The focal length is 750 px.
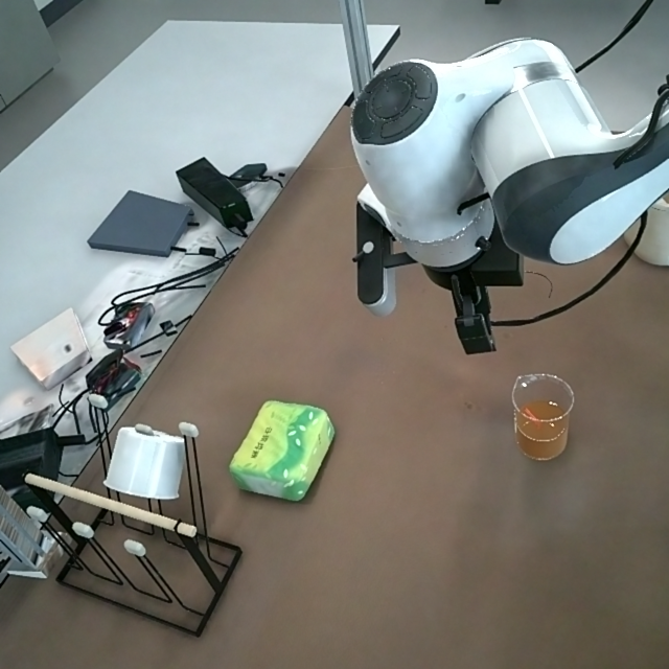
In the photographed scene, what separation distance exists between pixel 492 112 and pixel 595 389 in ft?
2.123

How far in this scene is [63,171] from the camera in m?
1.765

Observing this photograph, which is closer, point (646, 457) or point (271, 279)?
point (646, 457)

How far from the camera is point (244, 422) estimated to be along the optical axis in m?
1.159

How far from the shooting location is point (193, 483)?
109.8 cm

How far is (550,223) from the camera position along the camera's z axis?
0.511 meters

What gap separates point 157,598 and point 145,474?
17.4 centimetres

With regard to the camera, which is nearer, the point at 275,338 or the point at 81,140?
the point at 275,338

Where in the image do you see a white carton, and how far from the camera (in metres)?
[54,363], 1.276 metres

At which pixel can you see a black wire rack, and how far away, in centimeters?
(81, 532), 86.7 centimeters

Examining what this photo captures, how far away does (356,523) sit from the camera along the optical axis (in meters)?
1.008

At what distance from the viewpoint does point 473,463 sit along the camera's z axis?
40.95 inches

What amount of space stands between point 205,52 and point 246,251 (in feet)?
2.995

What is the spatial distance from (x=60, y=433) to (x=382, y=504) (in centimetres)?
54.3

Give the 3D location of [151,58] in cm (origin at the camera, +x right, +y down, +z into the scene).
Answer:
(-51.5, -77.7, 210.9)

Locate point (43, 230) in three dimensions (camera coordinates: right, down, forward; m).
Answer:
(-0.625, -0.223, 1.611)

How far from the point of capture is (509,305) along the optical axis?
123.1 centimetres

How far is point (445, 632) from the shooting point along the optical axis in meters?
0.889

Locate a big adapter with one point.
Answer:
(232, 214)

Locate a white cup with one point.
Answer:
(152, 471)

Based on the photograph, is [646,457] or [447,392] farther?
[447,392]

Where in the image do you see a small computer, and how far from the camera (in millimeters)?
(137, 229), 1512 millimeters

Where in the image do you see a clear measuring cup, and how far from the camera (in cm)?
(555, 414), 101.6 cm
